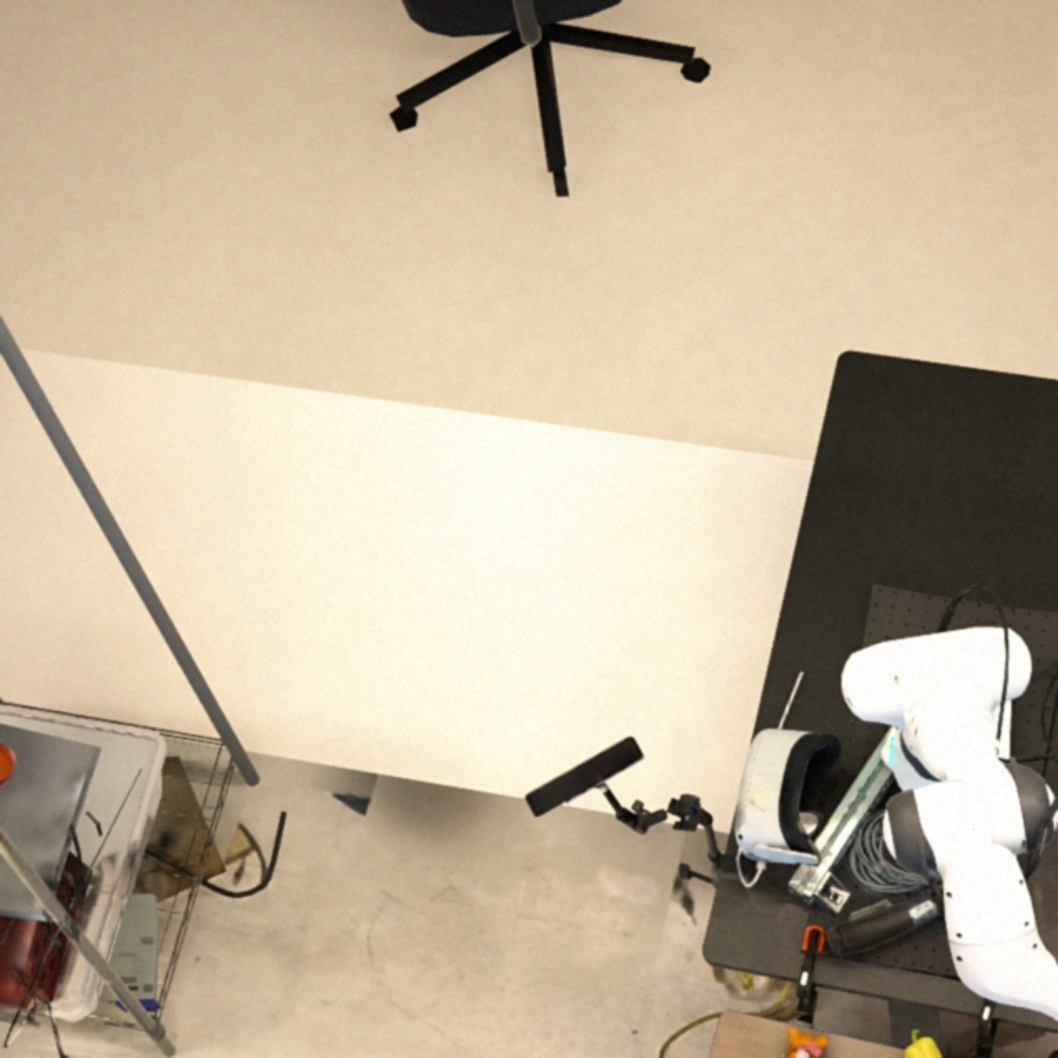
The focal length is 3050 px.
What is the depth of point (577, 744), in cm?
544.8
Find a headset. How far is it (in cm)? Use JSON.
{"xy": [781, 827], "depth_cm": 435.6}
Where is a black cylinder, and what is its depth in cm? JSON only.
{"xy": [860, 936], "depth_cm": 436.4}
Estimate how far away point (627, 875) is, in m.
5.322
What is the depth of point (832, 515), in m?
4.734
